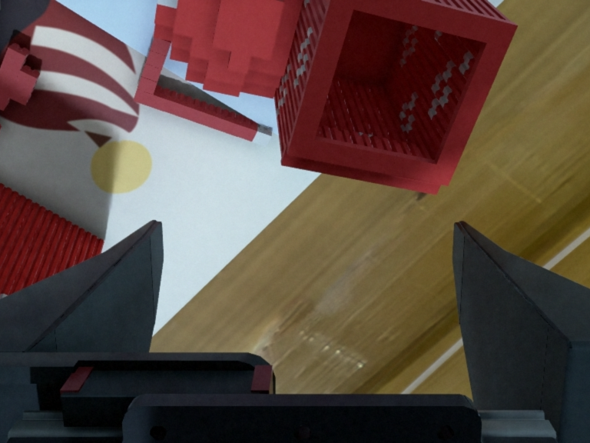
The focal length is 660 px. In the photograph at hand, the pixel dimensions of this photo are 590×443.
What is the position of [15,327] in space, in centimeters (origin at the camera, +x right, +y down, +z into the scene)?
(-4.9, 1.9, 11.8)

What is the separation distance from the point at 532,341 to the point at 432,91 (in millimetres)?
128

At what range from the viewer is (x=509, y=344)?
0.135m

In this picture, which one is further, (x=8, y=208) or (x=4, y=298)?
(x=8, y=208)

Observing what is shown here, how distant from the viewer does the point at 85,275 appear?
142mm

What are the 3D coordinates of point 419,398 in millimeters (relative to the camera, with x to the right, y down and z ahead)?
(17, 25, 92)

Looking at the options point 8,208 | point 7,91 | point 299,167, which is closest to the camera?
point 299,167

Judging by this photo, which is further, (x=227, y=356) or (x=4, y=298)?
(x=4, y=298)

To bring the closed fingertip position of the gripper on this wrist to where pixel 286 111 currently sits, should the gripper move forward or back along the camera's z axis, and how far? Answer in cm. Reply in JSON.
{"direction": "forward", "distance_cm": 4.2}

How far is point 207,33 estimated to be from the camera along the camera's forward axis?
0.233 m

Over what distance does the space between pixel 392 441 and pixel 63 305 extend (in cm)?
6.9

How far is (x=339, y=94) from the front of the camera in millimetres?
264

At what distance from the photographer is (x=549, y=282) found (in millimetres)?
133

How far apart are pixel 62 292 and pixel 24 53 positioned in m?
0.174

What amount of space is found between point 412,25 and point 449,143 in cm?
7.4

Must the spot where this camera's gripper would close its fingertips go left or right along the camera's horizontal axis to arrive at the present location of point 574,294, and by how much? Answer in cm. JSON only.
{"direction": "right", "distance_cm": 5.0}

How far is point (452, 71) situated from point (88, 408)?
0.527 feet

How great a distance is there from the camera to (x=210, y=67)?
0.788 ft

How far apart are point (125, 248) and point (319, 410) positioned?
84 millimetres

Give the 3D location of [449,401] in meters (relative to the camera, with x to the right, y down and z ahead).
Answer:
(0.021, 0.025, 0.092)

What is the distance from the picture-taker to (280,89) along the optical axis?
245 millimetres

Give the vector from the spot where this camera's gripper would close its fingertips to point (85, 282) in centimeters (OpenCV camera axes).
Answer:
(-4.7, 0.0, -4.9)

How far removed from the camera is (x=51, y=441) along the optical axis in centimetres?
9.6

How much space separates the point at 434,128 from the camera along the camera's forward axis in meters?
0.222

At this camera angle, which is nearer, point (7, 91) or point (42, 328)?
point (42, 328)

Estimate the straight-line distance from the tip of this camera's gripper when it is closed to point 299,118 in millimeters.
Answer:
46

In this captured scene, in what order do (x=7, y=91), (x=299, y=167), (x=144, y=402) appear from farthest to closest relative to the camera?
(x=7, y=91)
(x=299, y=167)
(x=144, y=402)
